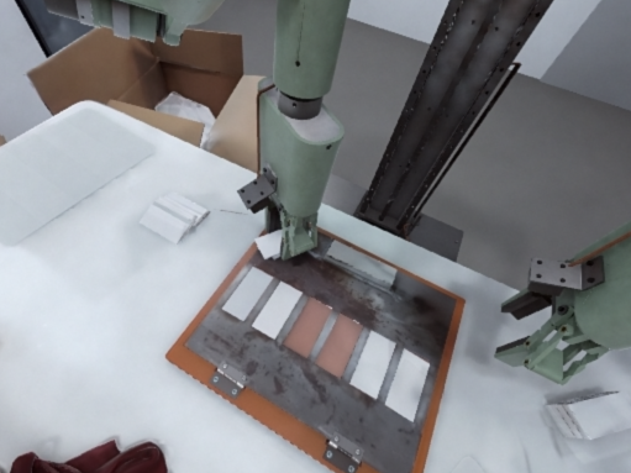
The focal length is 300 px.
distance from camera to the white rectangular block at (620, 408)?
A: 79 centimeters
B: 37 centimeters
B: 37 centimeters
distance from camera to the translucent sheet at (89, 150)?
A: 24 centimeters
B: 110 centimeters
C: 51 centimeters
D: 235 centimeters
C: 51 centimeters
distance from camera to the rectangular board at (362, 292)?
A: 42 centimeters
B: 87 centimeters
A: 42 centimeters
distance from camera to point (518, 225)?
A: 165 centimeters
B: 79 centimeters
A: 165 centimeters
distance from camera to point (394, 376)?
A: 120 centimeters
B: 37 centimeters
C: 218 centimeters
D: 66 centimeters
B: 37 centimeters
distance from camera to the white strip at (269, 314)?
A: 23 centimeters
B: 63 centimeters
C: 38 centimeters
C: 38 centimeters
So which is further, point (314, 435) or point (383, 327)?
A: point (383, 327)
B: point (314, 435)
A: point (383, 327)
Measure the white strip at (269, 314) to the translucent sheet at (89, 150), straight line.
A: 71 centimeters
B: 45 centimeters
B: 45 centimeters
